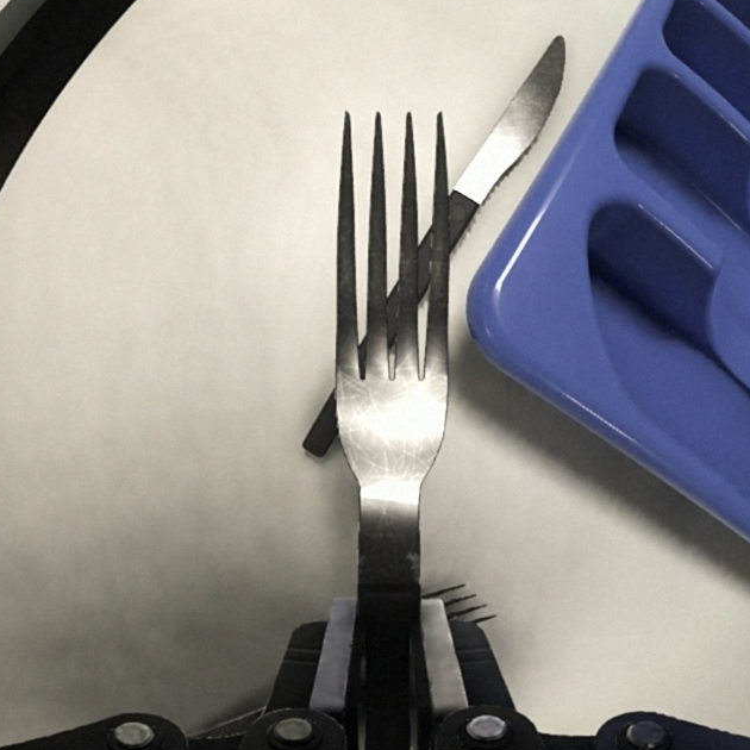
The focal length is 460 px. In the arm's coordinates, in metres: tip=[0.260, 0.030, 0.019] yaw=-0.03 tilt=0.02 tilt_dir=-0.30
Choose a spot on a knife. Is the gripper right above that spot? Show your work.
Knife: at (494, 162)
Where the gripper would land: (384, 518)
Error right in the image: about 0.044 m
Error up in the image: about 0.138 m
Image right, in the arm's axes = (cos(yaw), sin(yaw)) = (cos(-0.03), sin(-0.03)) = (1.000, -0.030)
Image up, in the arm's axes = (-sin(yaw), cos(yaw)) = (0.030, 1.000)
Move = error right * image right + error up * image up = 0.044 * (1.000, -0.030) + 0.138 * (0.030, 1.000) = (0.048, 0.137) m
Target = tip + move = (0.260, 0.030) + (0.048, 0.137) = (0.308, 0.167) m
Length of the move = sqrt(0.048^2 + 0.137^2) = 0.145 m
Lined up (within 0.02 m)? 0.145 >= 0.02, so no
